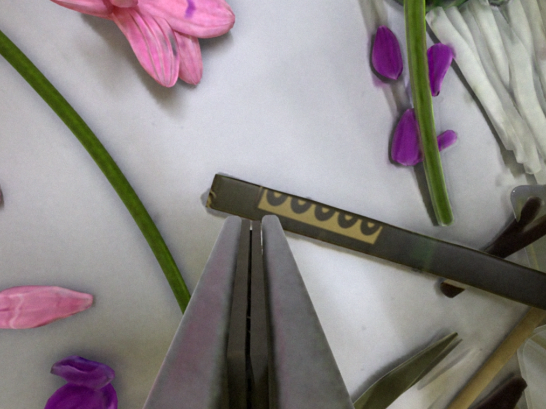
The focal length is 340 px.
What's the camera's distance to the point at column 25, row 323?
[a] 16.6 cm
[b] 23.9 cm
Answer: a
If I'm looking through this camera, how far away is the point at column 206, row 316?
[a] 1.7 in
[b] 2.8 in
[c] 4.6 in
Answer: a
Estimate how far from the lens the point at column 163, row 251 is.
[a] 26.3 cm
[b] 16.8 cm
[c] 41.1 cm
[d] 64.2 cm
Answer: b
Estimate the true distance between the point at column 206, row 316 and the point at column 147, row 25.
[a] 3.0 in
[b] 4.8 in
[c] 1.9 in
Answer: b
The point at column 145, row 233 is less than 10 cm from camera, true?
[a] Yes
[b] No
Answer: b
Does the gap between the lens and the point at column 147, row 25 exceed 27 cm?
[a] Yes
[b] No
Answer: b
